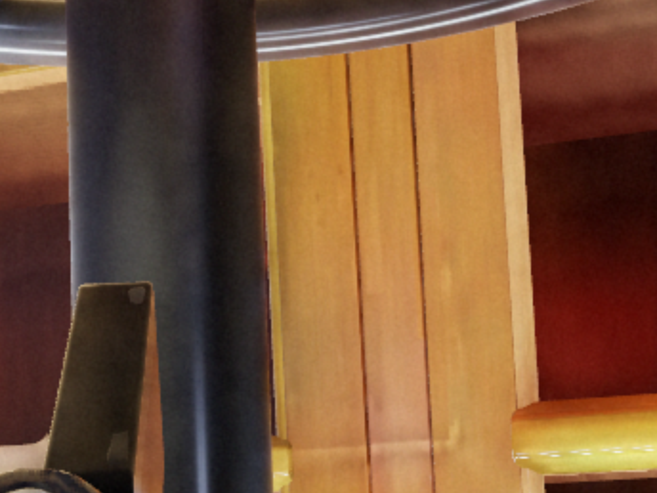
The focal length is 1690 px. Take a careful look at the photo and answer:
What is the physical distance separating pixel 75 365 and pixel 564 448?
2.969 feet

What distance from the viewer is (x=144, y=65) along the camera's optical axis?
316 millimetres

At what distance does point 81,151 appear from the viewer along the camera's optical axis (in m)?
0.321

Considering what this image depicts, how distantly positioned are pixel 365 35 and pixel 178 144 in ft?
0.585

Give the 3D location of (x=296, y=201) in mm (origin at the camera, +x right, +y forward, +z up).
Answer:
(-21, 1112, 29)

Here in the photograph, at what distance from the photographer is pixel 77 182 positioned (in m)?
0.321

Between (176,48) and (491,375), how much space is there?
0.758 metres

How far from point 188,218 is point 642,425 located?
743 millimetres

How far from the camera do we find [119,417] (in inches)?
5.28

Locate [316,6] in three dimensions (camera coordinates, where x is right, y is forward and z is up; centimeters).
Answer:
(-0.4, 48.5, 6.8)

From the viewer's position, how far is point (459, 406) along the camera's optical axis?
1.057 meters

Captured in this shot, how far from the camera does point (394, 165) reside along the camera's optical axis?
1.098 metres

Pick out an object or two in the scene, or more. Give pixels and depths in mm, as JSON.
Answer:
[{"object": "dark coat rack", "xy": [157, 73], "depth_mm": 316}]

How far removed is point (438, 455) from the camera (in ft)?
3.463

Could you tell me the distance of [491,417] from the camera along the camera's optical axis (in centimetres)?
105.0
